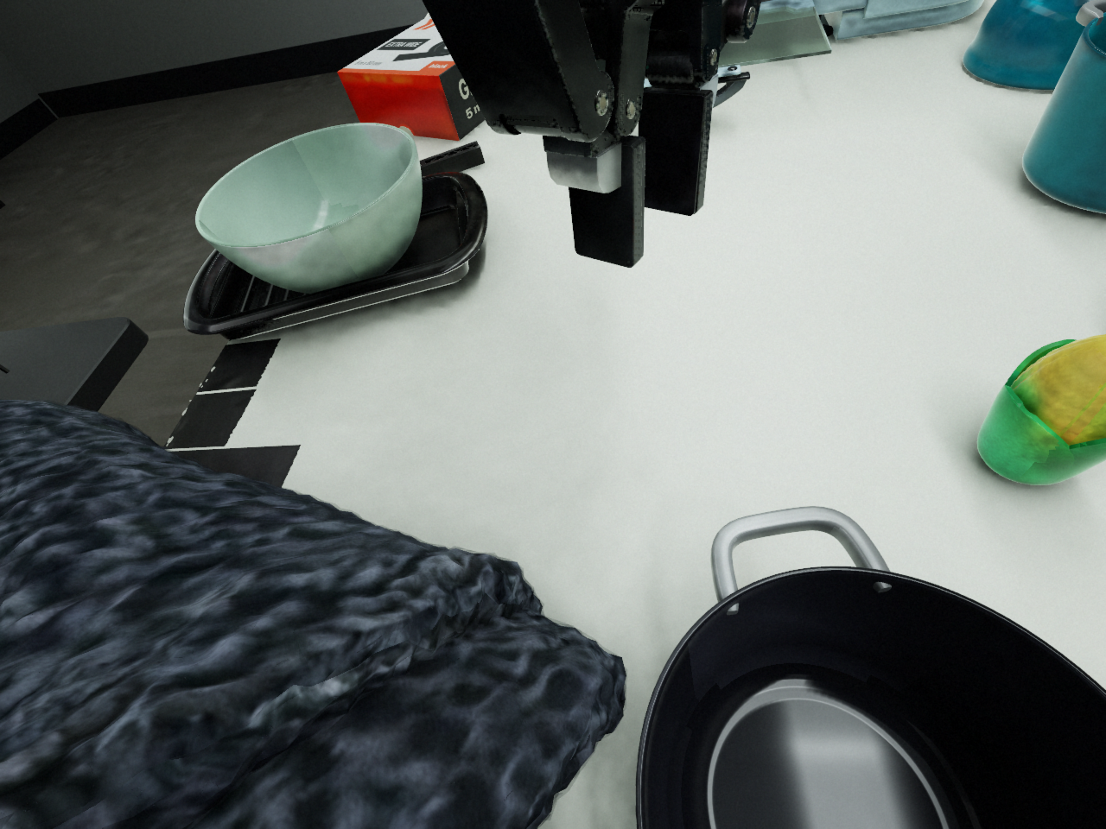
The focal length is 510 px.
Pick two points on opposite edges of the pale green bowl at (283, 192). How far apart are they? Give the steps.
Real size ≈ 14.9 cm
Edges: (206, 240), (421, 183)
Apparent size = √((421 - 206)² + (240 - 183)²) = 222 px
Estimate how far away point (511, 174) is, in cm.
49.2
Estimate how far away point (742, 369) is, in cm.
29.8
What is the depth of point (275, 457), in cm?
32.3
